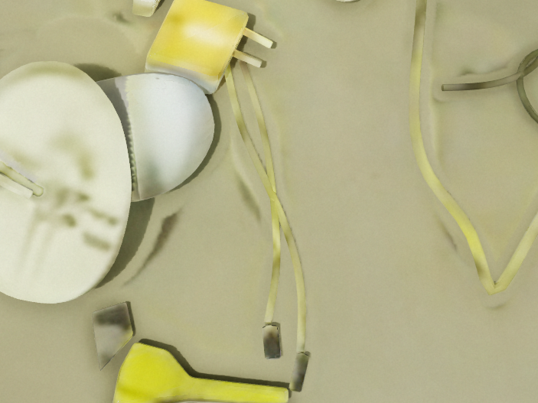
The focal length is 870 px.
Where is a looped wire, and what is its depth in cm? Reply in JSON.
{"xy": [520, 86], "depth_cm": 62.3}
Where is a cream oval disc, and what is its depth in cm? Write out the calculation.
Position in the image: (37, 203)
Endpoints: (42, 61), (118, 253)
Apparent size = √((118 - 42)² + (253 - 61)²) = 206 px
Actual size ≈ 11.8 cm
Distance = focal length × actual size / apparent size = 870 × 11.8 / 206 = 49.8 cm
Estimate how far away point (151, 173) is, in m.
0.510
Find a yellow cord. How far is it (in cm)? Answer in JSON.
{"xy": [299, 378], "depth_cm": 50.9}
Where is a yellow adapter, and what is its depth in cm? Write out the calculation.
Position in the image: (184, 48)
Endpoints: (159, 29), (260, 65)
Apparent size = √((260 - 159)² + (65 - 29)²) = 107 px
Actual size ≈ 7.1 cm
Distance = focal length × actual size / apparent size = 870 × 7.1 / 107 = 57.7 cm
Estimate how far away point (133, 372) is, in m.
0.486
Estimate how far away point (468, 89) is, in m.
0.615
